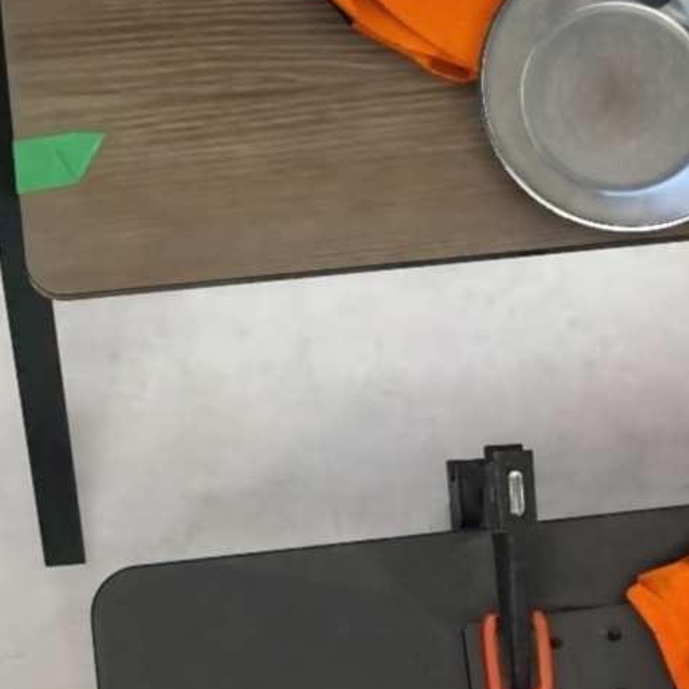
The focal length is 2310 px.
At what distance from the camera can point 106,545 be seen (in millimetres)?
1704

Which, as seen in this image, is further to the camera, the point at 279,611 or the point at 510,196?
the point at 510,196

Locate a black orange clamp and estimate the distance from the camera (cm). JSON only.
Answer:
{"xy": [475, 500], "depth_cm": 102.7}

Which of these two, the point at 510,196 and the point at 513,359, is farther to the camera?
the point at 513,359

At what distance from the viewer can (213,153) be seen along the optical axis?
1056 mm

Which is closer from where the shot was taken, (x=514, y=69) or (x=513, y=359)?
(x=514, y=69)

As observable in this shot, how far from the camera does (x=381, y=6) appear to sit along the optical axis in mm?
1063

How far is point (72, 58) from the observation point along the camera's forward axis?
1058 mm

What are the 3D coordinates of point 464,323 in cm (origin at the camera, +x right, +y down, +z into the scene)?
(9.2, -1.6, 176.6)

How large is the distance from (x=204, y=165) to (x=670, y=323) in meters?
0.798

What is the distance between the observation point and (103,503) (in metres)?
1.709

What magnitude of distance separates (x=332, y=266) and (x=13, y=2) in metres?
0.190

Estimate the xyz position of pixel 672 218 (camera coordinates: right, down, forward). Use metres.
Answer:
(0.147, -0.057, 1.043)

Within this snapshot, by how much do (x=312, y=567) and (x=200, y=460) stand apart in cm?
75.0

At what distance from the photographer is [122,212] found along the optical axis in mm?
1048

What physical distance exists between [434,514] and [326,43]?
255mm

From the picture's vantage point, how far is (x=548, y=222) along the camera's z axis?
1.063m

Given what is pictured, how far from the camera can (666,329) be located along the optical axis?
178.4cm
